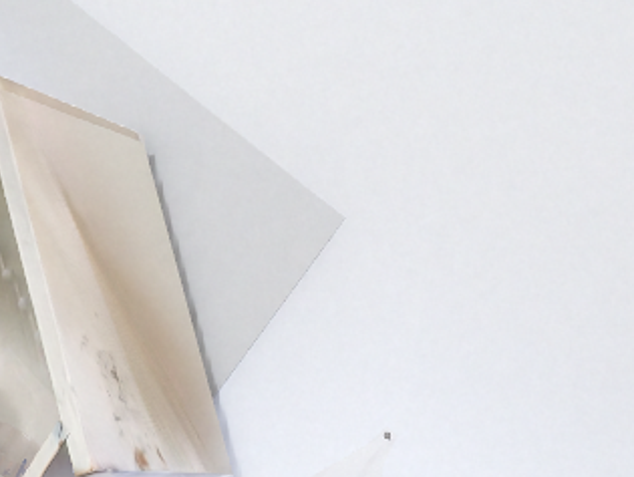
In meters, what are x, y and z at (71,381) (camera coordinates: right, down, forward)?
(-0.174, 0.101, 1.261)

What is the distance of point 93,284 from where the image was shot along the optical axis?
52.93 inches

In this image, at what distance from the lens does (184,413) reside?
4.611 ft

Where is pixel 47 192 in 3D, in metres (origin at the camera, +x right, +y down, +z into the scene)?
(-0.200, -0.035, 1.328)

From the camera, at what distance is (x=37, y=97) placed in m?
1.367

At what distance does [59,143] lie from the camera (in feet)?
4.510

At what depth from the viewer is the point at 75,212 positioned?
1358 millimetres

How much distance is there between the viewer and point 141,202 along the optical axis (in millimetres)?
1474

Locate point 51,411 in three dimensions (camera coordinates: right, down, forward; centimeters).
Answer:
(-22.6, 14.7, 151.4)

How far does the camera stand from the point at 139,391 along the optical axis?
135.1 cm

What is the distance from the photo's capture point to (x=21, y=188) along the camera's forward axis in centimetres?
129.6

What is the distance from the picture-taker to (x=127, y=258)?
4.632 ft
